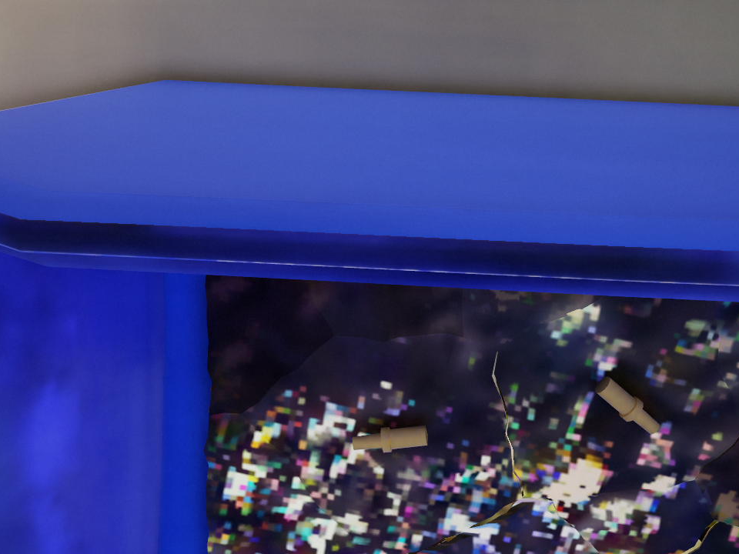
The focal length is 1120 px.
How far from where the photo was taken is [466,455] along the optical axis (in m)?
0.13

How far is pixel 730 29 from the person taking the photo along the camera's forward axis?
12.0 centimetres

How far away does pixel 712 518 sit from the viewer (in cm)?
13.6

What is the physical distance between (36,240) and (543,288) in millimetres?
32

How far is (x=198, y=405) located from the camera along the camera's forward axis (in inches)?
5.51

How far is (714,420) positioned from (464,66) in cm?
5.1

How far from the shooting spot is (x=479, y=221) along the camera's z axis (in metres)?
0.07

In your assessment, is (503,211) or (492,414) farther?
(492,414)

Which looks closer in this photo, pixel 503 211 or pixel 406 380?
pixel 503 211

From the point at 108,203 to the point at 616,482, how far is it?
83 mm

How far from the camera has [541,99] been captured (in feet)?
0.40

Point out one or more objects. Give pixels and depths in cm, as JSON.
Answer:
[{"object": "pin", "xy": [408, 440], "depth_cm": 13.1}]

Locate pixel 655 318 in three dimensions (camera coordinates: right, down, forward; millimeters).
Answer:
(32, 5, 126)

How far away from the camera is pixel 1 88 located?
0.13m

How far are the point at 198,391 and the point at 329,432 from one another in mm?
18

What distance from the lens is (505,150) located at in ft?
0.33

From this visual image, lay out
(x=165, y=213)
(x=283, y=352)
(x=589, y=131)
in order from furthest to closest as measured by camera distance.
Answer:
(x=283, y=352) > (x=589, y=131) > (x=165, y=213)

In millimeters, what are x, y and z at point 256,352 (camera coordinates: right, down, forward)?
(-13, 9, 130)
